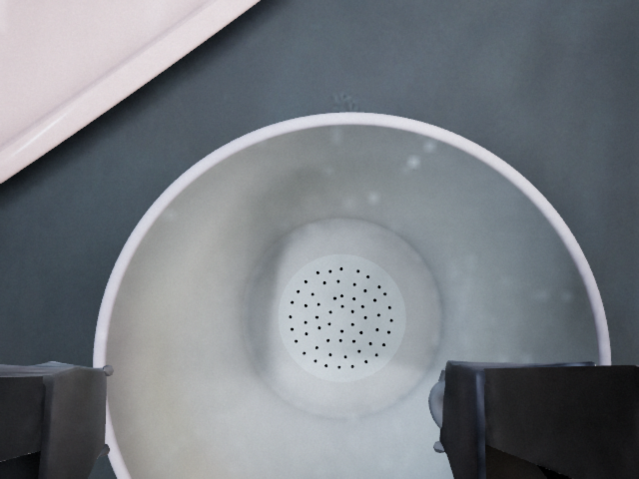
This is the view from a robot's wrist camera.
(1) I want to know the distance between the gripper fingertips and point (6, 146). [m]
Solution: 0.193 m
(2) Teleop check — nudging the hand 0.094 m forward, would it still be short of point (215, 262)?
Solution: yes
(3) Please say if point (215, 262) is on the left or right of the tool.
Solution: left
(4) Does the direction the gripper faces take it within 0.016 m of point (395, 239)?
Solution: no
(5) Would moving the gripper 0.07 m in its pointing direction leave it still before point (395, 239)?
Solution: yes
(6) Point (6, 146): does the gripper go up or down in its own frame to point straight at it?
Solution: up
